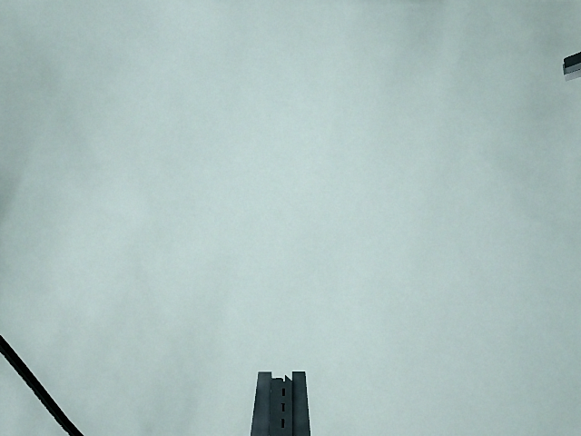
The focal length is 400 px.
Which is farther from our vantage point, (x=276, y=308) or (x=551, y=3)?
(x=551, y=3)

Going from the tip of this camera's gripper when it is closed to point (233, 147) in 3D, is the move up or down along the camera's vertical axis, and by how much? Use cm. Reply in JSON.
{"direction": "up", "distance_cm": 8.2}

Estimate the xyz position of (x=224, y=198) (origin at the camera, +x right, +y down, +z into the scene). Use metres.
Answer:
(-0.033, -0.010, 0.196)

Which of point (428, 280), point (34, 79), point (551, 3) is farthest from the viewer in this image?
point (551, 3)

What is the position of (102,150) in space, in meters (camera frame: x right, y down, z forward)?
(-0.082, -0.030, 0.173)

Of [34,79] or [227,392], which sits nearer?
[34,79]

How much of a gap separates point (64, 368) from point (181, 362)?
48 mm

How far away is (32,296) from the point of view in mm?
159

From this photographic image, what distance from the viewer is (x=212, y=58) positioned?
0.20m

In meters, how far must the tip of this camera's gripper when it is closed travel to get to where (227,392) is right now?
0.10

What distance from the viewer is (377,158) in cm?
24.0

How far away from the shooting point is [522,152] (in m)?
0.30

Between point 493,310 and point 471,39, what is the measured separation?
0.19 meters

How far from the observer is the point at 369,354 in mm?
230

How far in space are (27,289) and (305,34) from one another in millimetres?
185

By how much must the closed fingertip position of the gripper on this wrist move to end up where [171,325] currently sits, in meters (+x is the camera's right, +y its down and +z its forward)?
(-0.053, 0.003, 0.076)

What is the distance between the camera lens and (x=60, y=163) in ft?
0.54

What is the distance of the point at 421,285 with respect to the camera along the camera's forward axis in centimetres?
25.1

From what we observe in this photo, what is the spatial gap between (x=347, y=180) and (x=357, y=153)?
18 millimetres

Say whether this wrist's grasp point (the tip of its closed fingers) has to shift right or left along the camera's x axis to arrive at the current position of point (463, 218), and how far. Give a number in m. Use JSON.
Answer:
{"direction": "right", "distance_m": 0.121}

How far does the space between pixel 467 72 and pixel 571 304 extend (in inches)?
8.11

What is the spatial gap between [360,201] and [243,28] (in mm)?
114

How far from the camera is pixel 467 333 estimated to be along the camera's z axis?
26.7cm

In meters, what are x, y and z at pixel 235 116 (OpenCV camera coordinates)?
(-0.028, -0.051, 0.201)

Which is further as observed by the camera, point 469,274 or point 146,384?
point 469,274

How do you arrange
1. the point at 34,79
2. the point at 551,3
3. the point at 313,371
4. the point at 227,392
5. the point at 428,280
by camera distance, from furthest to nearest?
the point at 551,3, the point at 428,280, the point at 313,371, the point at 227,392, the point at 34,79

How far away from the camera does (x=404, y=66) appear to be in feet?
0.83
